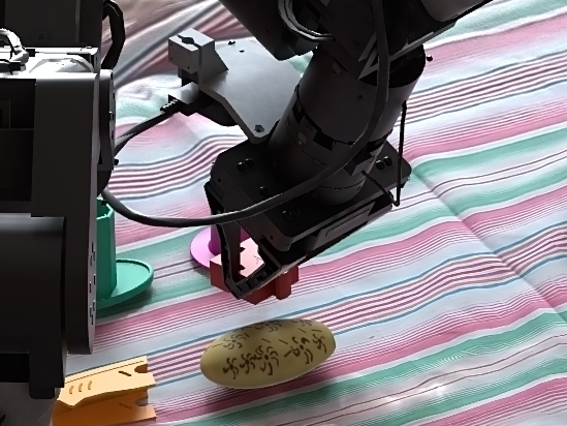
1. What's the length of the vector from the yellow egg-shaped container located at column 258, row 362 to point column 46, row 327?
63 centimetres
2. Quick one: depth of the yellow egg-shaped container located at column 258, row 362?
286 centimetres
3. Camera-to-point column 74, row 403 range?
282 centimetres
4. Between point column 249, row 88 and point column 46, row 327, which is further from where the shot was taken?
Point column 249, row 88
